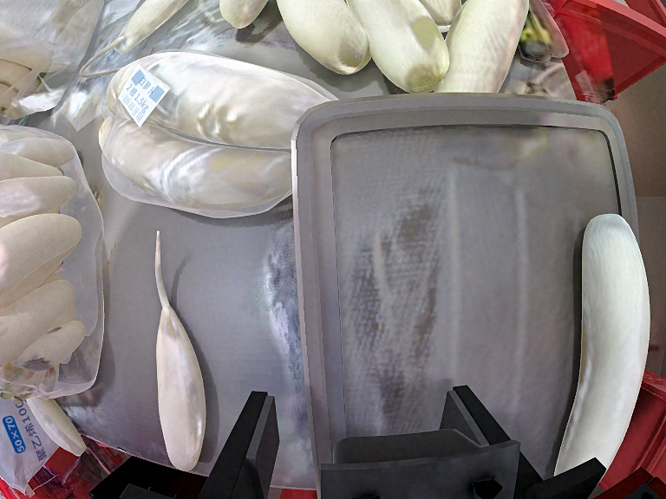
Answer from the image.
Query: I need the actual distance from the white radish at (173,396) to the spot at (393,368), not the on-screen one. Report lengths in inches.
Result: 8.4 in
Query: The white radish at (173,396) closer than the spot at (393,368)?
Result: Nope
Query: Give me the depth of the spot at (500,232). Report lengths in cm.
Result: 15.3 cm
